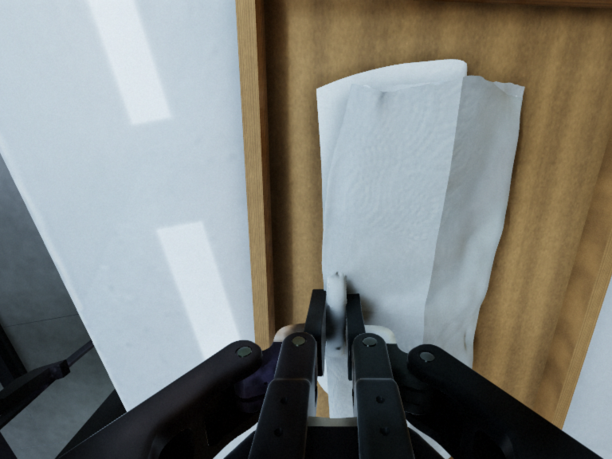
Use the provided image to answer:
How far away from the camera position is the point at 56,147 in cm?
18.6

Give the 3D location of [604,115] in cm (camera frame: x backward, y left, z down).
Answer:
(-14.2, -15.0, -5.7)

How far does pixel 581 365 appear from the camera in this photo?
167 millimetres

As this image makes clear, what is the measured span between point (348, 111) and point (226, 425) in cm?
12.4

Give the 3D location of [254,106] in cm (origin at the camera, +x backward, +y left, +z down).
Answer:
(-14.4, 2.2, -5.5)

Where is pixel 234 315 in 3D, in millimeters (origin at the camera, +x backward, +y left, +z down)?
(-208, 44, 55)

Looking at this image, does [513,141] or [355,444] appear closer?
[355,444]

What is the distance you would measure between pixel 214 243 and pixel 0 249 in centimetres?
143.7

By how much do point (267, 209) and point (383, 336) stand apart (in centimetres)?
8.5

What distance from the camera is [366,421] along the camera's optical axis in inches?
2.99

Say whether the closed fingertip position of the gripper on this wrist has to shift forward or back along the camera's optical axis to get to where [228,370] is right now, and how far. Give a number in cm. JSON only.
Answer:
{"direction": "back", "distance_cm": 5.6}

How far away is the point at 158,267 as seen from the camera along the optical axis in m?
0.203

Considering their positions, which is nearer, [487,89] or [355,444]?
[355,444]

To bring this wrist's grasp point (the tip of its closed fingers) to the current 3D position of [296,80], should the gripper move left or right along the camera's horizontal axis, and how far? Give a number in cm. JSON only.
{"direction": "left", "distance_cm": 1.9}

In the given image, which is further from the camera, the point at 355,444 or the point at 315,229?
the point at 315,229

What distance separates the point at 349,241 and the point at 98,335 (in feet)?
0.607

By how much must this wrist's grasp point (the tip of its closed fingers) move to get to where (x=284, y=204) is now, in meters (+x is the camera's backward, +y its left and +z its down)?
(-0.016, 0.027, -0.053)

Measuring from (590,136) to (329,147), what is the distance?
13.4cm

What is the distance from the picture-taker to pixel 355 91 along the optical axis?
0.126 meters

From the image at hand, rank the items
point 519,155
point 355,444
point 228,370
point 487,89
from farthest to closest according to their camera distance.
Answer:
point 519,155 > point 487,89 > point 228,370 > point 355,444

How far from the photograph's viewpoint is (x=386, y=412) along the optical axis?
0.256 ft

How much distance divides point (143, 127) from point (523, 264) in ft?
0.736

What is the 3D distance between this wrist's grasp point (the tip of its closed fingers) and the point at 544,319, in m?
0.134

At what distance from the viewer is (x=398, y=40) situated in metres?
0.144

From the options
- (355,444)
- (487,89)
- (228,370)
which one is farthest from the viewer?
(487,89)

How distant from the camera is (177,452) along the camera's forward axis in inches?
3.88

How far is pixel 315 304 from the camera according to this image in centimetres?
14.0
